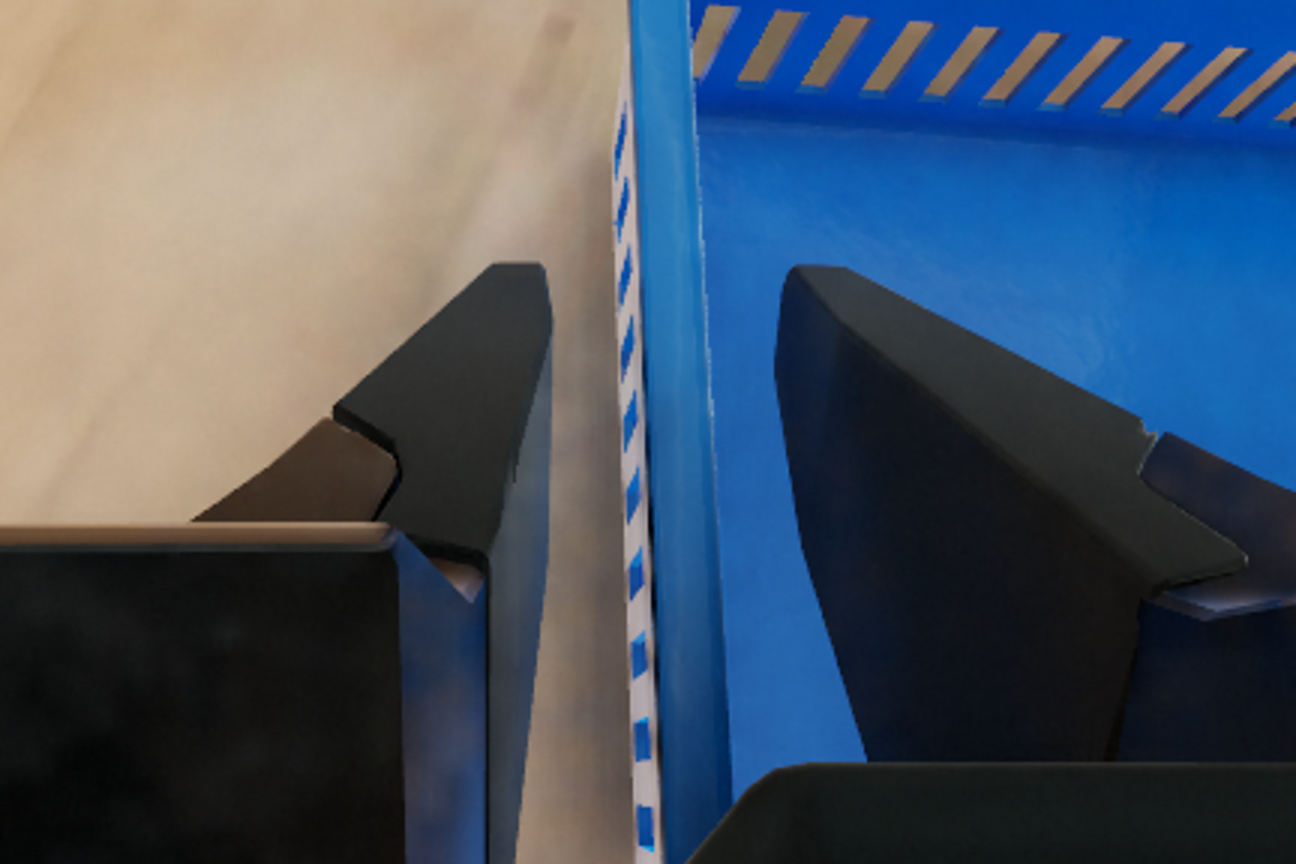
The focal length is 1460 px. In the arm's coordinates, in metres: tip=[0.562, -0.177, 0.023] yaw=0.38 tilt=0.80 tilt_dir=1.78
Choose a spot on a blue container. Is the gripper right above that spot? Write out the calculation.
Blue container: pixel (1279, 295)
Where the gripper would land: (557, 449)
Offset right in the picture: about 0.083 m
Offset up in the picture: about 0.020 m
Picture right, in the arm's axes = (cos(yaw), sin(yaw)) = (cos(0.38), sin(0.38)) = (0.929, 0.371)
Picture up, in the arm's axes = (-sin(yaw), cos(yaw)) = (-0.371, 0.929)
Move = offset right * picture right + offset up * picture up = 0.083 * (0.929, 0.371) + 0.020 * (-0.371, 0.929) = (0.070, 0.049) m
Goal = tip + move = (0.562, -0.177) + (0.070, 0.049) = (0.632, -0.128) m
Distance to move = sqrt(0.070^2 + 0.049^2) = 0.085 m
Lined up (within 0.02 m)? 0.085 >= 0.02, so no
